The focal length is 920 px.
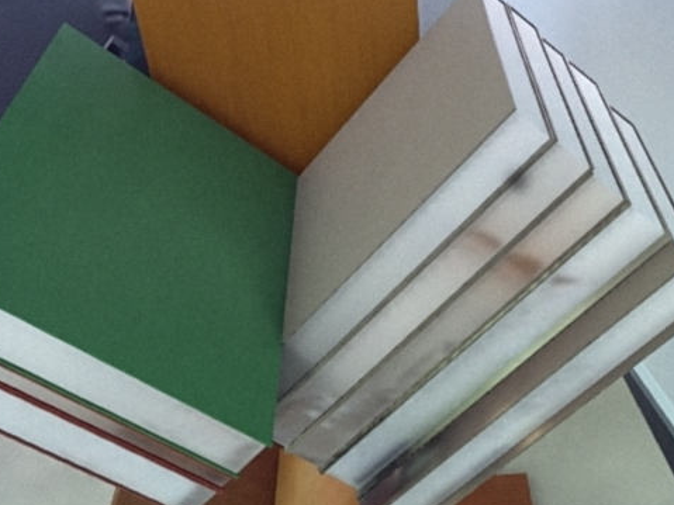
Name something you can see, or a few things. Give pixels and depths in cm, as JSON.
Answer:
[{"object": "grey book", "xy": [545, 303], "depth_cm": 45.4}, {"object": "green book", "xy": [149, 273], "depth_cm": 44.2}, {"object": "red book", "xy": [31, 425], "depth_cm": 41.2}, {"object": "red-brown book", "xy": [56, 401], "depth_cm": 40.3}]

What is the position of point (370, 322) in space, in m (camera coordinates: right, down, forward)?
(0.017, 0.035, 0.465)

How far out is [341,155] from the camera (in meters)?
0.552

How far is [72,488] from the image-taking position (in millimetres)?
863

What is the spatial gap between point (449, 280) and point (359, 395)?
90mm

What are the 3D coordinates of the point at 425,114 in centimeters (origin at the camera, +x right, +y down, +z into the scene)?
(4.5, -7.1, 47.3)

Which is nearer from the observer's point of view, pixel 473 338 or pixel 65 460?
pixel 65 460

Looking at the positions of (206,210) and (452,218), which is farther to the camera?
(206,210)

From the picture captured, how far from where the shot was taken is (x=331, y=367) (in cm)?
48.4

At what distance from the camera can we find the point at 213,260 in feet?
1.577

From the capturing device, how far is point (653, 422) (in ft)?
4.513

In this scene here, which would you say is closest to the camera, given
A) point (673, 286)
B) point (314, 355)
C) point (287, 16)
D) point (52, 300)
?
point (52, 300)

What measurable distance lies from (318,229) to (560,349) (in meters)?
0.149

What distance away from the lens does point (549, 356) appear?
1.494 feet

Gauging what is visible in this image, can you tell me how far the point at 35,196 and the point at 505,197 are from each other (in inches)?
8.44

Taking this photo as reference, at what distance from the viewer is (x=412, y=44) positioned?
565 millimetres

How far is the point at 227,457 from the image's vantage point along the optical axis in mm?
423

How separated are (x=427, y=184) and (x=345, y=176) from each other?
108 millimetres
